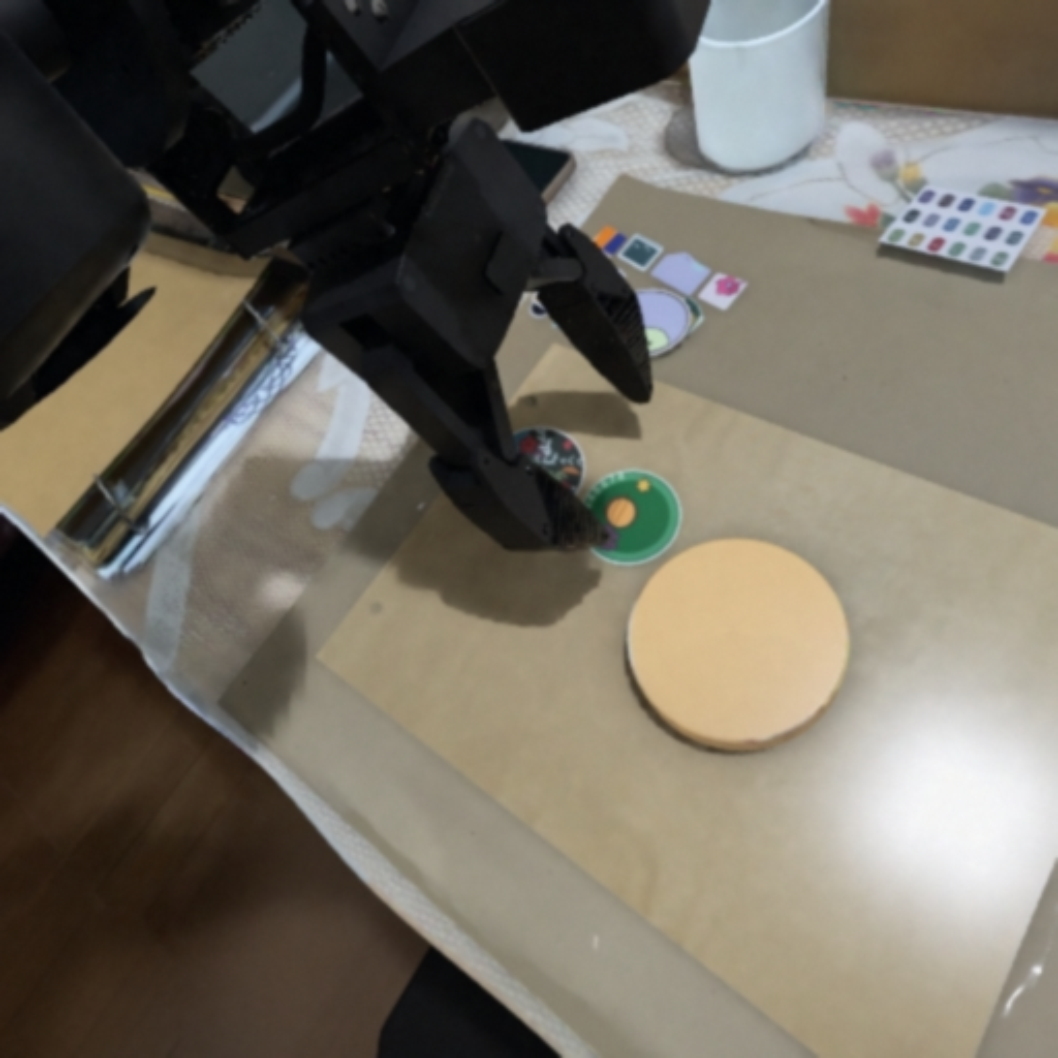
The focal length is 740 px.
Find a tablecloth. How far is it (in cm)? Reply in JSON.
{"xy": [323, 490], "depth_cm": 45.8}
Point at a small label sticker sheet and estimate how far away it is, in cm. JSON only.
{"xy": [982, 228], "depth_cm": 39.2}
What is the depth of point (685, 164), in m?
0.49
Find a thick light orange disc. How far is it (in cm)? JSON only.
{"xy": [711, 654], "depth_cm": 31.9}
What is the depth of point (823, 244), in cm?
42.4
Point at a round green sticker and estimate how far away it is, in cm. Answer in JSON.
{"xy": [656, 517], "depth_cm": 37.3}
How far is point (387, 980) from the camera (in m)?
1.04
